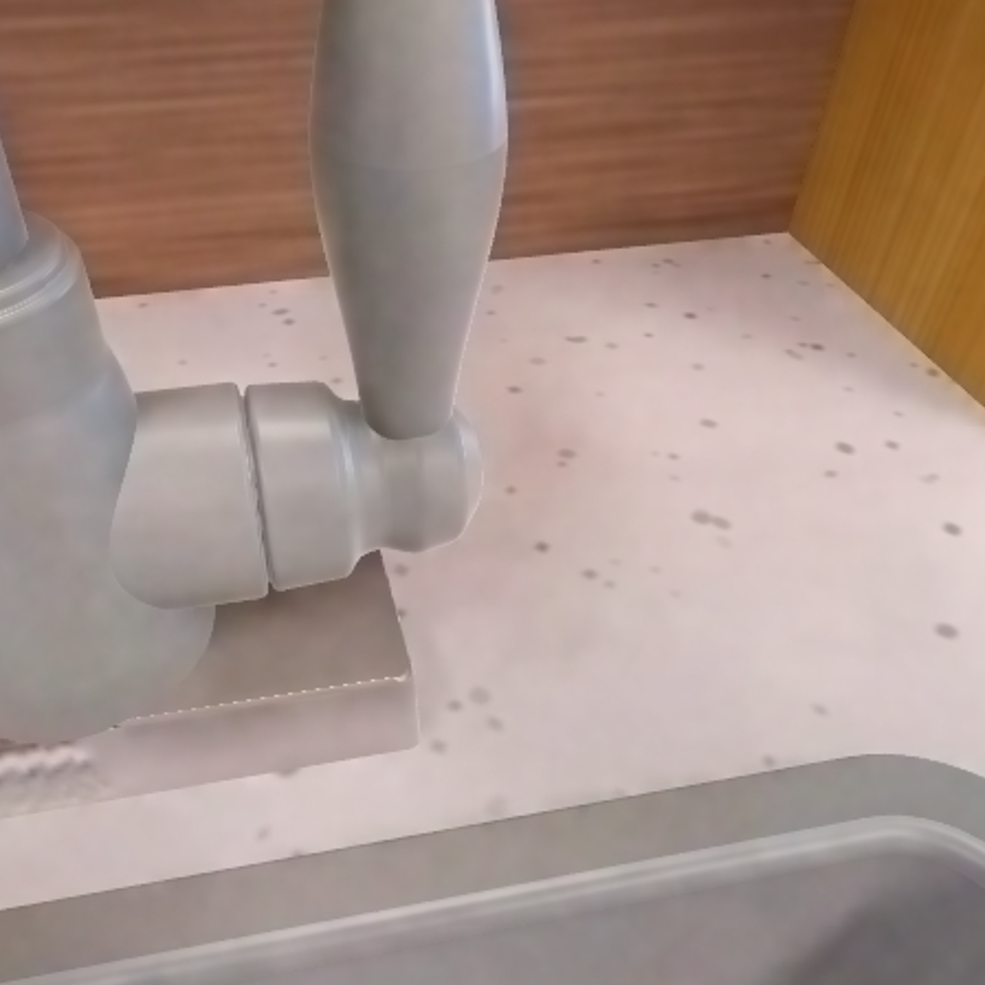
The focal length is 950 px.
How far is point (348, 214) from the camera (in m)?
0.101
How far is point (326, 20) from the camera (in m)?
0.093
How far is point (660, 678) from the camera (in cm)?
15.7
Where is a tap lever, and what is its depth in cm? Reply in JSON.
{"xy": [412, 45], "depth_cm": 8.9}
